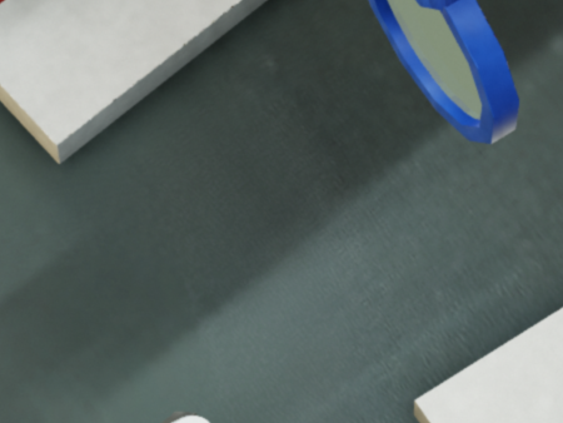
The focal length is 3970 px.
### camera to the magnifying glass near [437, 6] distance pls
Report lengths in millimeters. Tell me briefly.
963 millimetres, roughly.

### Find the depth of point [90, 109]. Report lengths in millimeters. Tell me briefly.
Maybe 1195 millimetres.

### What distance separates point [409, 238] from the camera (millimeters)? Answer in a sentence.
Point [409, 238] sits about 1196 millimetres away.

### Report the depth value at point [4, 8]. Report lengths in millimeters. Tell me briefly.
Looks like 1208 millimetres.

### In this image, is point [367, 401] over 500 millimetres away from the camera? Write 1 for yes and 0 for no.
1

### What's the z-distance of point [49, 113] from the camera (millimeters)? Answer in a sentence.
I'd estimate 1195 millimetres.

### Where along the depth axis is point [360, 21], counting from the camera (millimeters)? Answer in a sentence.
It's roughly 1223 millimetres from the lens.

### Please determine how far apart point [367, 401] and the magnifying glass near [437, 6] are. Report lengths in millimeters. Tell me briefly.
roughly 239 millimetres

